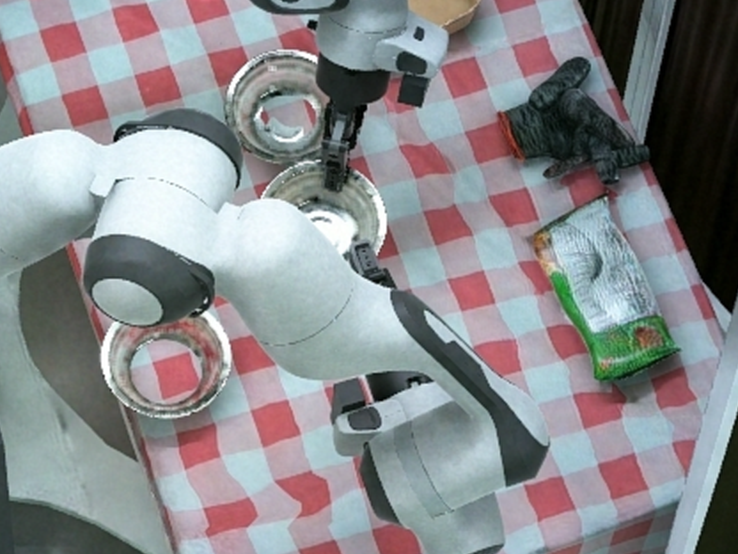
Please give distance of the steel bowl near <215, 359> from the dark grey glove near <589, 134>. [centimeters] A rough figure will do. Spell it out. forty-seven centimetres
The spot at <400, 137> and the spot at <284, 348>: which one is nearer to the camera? the spot at <284, 348>
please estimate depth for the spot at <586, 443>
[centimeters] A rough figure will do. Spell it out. four hundred sixty-three centimetres
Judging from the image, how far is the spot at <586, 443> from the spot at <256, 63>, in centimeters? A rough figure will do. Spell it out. fifty-four centimetres
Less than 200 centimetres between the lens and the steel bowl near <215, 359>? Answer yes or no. no
